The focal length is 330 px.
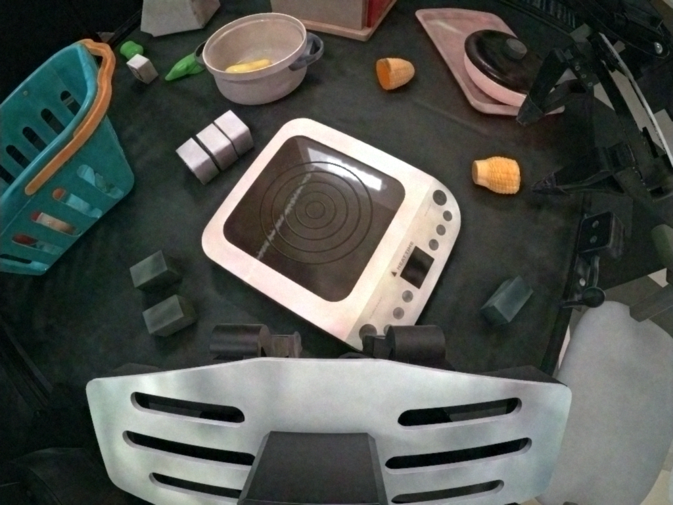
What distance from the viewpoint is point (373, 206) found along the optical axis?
255mm

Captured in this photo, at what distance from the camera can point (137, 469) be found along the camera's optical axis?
75 millimetres

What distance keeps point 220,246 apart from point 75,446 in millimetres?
241

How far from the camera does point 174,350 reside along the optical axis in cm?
25.5

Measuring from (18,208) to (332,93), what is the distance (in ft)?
1.081

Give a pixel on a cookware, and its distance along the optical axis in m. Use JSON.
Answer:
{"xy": [521, 73], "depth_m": 0.290}

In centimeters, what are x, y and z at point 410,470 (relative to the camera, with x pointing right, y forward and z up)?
(2.0, 7.5, -6.0)

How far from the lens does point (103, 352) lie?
0.253 m

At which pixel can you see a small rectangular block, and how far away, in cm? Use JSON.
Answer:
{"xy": [172, 312], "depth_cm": 23.6}

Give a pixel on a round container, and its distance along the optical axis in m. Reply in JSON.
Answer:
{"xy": [276, 33], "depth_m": 0.332}

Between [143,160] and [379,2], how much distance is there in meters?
0.353

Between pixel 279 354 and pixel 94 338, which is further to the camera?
pixel 94 338

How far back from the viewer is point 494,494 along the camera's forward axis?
0.242 feet

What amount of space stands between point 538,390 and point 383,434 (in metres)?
0.045

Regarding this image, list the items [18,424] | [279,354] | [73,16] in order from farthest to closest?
[73,16] > [18,424] > [279,354]

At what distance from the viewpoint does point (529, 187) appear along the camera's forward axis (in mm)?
298

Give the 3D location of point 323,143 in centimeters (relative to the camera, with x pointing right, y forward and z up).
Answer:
(-1.1, 27.4, 9.4)

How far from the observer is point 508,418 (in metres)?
0.074

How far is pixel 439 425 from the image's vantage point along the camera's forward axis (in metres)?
0.075

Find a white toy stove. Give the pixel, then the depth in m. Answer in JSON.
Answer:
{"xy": [293, 246], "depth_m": 0.246}

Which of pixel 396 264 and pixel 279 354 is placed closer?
pixel 279 354

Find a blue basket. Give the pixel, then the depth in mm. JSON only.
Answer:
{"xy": [54, 165], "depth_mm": 177}
